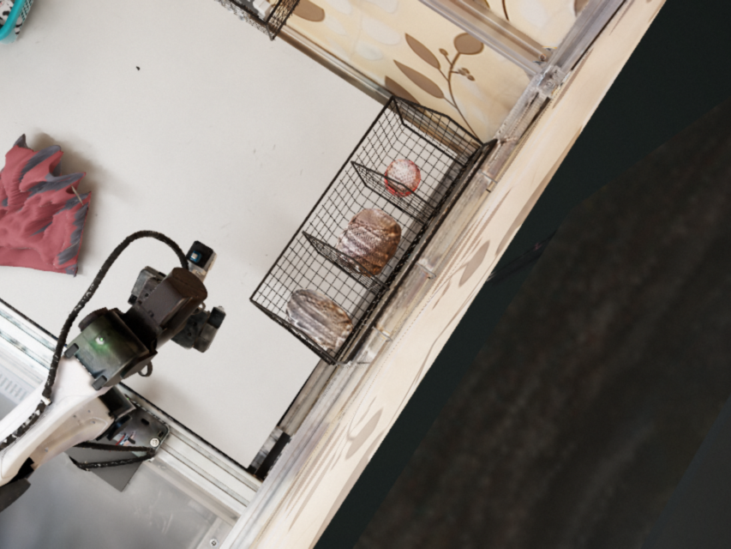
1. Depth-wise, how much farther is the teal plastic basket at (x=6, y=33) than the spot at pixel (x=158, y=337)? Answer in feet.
About 1.1 ft.
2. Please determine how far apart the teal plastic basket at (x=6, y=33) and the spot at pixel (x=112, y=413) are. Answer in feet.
About 2.3 ft.
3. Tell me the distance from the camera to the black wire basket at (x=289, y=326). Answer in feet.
About 3.3 ft.
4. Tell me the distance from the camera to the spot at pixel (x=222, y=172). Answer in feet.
About 4.7 ft.
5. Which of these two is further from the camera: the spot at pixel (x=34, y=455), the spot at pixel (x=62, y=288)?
The spot at pixel (x=62, y=288).
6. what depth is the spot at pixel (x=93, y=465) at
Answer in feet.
About 4.3 ft.
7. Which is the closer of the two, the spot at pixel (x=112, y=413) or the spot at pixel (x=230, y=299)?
The spot at pixel (x=112, y=413).
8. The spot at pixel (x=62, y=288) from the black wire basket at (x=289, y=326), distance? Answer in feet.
About 2.0 ft.
